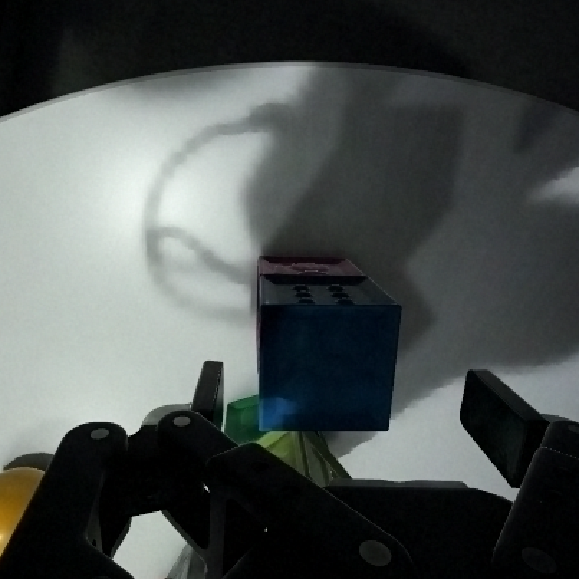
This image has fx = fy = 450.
How much should the claw move across and up or down to aim at the blue block @ (339, 336) in centimetres?

0.1 right / 1.2 up

How much should the claw move across and up or down to aim at the pink block @ (302, 266) in centimetres?

0.6 left / 2.2 up

How much should the claw move across and up or down to aim at point (308, 181) in centimetres?

0.1 left / 6.7 up

How much should the claw move across and up or down to aim at point (76, 197) in centimetres?

13.4 left / 5.8 up

fingertips to the blue block @ (339, 336), forward component along the gripper's pointing direction only in centimetres? Number only.

0.6

From the fingertips, how far forward (along the gripper axis) is the pink block @ (302, 266) in centimetres? Number only.

8.8

Forward distance along the tool axis, fingertips to point (76, 197) in centimetres? Number only.

11.1

